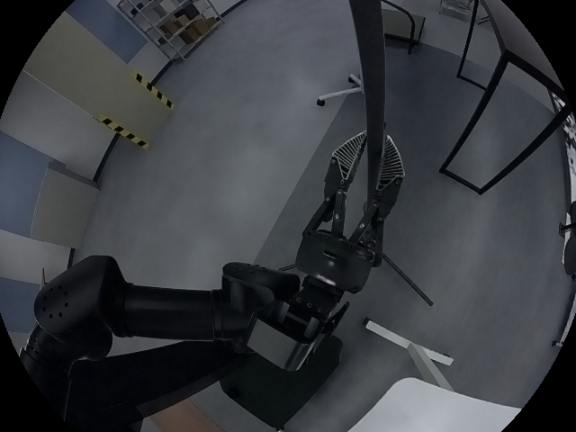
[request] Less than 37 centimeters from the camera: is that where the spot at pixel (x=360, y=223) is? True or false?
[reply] True
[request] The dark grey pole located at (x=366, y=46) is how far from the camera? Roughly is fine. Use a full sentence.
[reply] From the lens, the dark grey pole located at (x=366, y=46) is about 9 centimeters away.
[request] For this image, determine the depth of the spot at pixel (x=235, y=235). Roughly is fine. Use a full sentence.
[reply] The depth of the spot at pixel (x=235, y=235) is 140 centimeters.
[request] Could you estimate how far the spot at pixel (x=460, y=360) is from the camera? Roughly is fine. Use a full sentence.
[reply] The distance between the camera and the spot at pixel (x=460, y=360) comes out to 72 centimeters.
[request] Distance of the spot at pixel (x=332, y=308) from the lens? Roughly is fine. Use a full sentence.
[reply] The camera depth at the spot at pixel (x=332, y=308) is 19 centimeters.
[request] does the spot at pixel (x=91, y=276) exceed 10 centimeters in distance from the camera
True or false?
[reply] True
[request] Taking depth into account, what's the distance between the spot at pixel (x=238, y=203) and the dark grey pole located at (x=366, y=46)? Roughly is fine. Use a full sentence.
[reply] In the real scene, the spot at pixel (x=238, y=203) and the dark grey pole located at (x=366, y=46) are separated by 142 centimeters, point to point.
